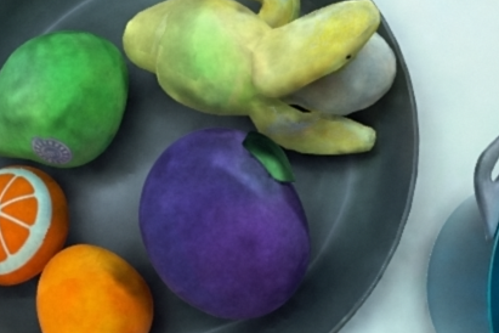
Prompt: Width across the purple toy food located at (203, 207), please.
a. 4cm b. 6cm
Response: b

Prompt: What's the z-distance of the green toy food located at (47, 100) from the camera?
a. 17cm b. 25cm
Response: a

